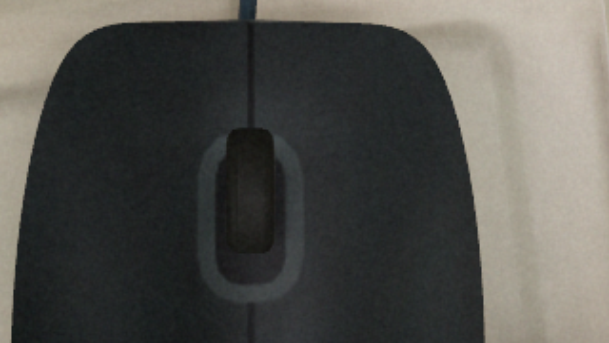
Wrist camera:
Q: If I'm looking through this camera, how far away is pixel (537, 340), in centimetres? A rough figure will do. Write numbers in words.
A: Seventeen centimetres.
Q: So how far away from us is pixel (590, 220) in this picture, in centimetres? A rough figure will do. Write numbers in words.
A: Seventeen centimetres.
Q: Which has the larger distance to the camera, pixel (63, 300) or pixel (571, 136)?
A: Pixel (571, 136).
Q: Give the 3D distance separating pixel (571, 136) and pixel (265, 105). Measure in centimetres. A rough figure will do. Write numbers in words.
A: Five centimetres.
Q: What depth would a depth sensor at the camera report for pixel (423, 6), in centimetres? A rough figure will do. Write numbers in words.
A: Sixteen centimetres.
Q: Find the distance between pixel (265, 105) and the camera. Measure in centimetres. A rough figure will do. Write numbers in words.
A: Fourteen centimetres.
